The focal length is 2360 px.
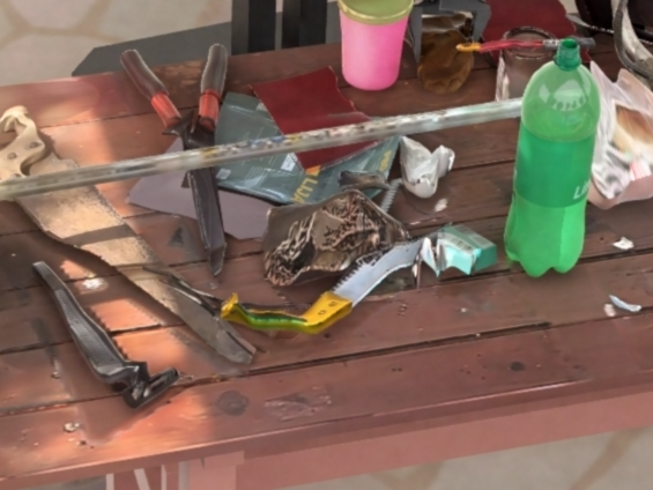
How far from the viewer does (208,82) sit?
3.291m

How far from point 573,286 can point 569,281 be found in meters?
0.010

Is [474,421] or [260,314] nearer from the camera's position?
[260,314]

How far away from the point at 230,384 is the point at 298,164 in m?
0.441

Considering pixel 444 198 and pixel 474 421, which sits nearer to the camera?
pixel 444 198

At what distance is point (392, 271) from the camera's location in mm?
3024

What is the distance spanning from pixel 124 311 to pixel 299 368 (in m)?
0.242

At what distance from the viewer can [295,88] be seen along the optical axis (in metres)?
3.350

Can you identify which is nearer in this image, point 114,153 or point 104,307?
point 104,307

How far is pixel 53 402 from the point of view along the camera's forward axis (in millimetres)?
2840

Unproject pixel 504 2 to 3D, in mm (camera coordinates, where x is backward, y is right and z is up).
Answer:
(-3549, 268, 364)

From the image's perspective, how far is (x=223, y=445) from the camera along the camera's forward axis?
2804 mm

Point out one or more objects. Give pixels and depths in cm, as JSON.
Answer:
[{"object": "rusty hand saw", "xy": [121, 246], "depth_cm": 304.6}, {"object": "patterned cloth", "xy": [361, 223], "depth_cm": 305.2}, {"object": "green soda bottle", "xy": [566, 106], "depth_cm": 287.3}]

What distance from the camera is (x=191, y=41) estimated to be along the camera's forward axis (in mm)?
4350

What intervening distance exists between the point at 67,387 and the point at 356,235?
438mm

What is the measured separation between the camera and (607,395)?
3.507 meters

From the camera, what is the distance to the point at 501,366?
9.588 feet

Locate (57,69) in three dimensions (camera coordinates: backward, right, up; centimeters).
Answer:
(-468.3, -53.4, 34.7)
